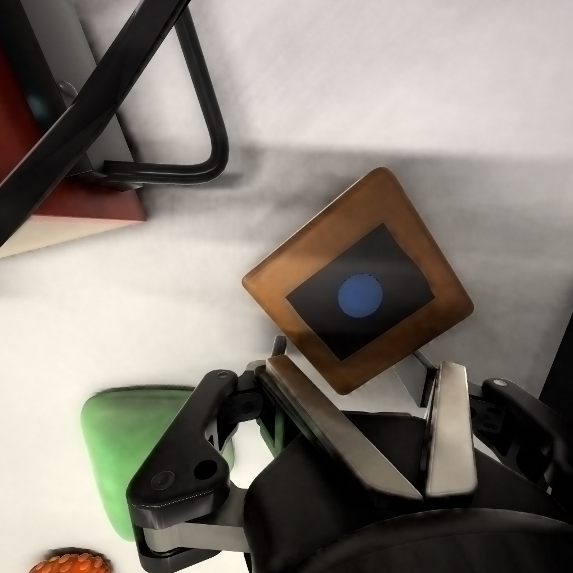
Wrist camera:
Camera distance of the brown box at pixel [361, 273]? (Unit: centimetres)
Estimated at 12.8 centimetres.
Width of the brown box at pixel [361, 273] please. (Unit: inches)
Around 3.3 inches across.
